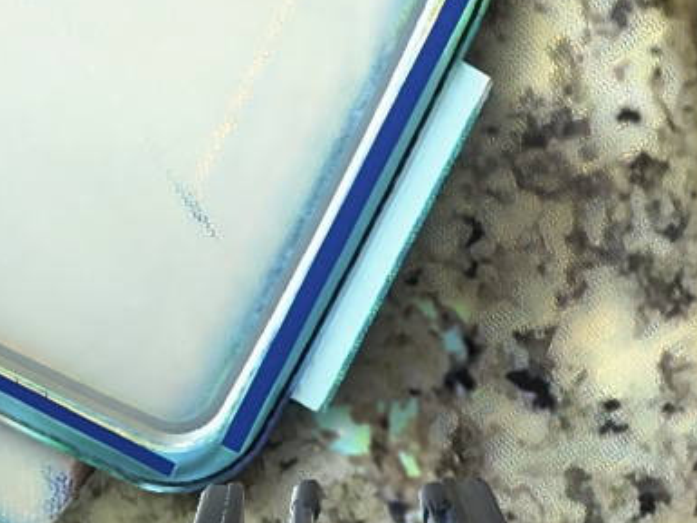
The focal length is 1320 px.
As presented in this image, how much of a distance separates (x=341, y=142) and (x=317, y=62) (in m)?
0.022

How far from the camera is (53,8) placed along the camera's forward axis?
1.126 ft

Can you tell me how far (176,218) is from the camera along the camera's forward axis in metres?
0.346

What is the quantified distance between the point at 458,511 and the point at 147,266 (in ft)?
0.600

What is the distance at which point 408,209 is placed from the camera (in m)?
0.328

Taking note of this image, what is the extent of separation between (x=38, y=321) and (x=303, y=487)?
23.5 cm

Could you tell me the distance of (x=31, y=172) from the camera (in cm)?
34.6

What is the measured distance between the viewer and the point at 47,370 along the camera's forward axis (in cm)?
35.0

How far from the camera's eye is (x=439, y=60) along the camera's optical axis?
337 millimetres

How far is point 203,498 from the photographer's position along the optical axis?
0.623 ft

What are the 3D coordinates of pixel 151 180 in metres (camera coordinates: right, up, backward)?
(-0.052, 0.021, -0.346)

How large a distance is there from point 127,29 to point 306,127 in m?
0.053

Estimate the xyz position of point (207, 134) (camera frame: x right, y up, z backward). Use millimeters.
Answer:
(-37, 33, -345)

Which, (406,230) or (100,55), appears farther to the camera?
(100,55)

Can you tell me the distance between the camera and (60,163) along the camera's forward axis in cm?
34.6

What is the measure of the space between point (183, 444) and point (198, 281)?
43mm

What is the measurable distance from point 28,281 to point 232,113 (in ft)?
0.231

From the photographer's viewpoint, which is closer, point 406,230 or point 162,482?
point 406,230

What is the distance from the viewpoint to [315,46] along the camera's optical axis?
34.3cm

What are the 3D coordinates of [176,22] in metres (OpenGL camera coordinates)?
(-0.045, 0.062, -0.343)
